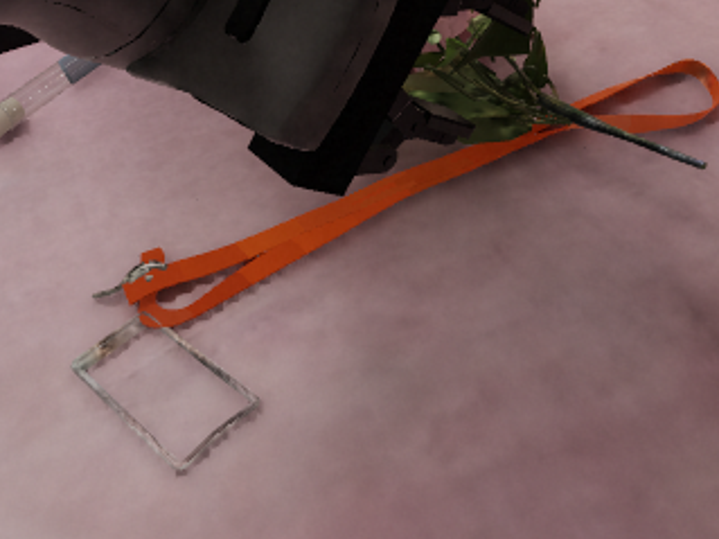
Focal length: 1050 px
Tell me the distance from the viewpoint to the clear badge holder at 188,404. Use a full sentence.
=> The range from the camera to the clear badge holder at 188,404 is 0.514m.
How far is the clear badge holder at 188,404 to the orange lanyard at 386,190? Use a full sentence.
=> The clear badge holder at 188,404 and the orange lanyard at 386,190 sit about 0.179m from each other.
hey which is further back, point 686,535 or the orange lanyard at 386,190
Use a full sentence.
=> Depth comparison of point 686,535 and the orange lanyard at 386,190: the farther is the orange lanyard at 386,190.
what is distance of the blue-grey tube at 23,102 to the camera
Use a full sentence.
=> The range from the camera to the blue-grey tube at 23,102 is 0.697m.
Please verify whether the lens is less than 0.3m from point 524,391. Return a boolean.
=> false
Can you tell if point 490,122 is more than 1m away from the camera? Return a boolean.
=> false
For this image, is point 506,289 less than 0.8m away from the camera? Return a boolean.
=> true
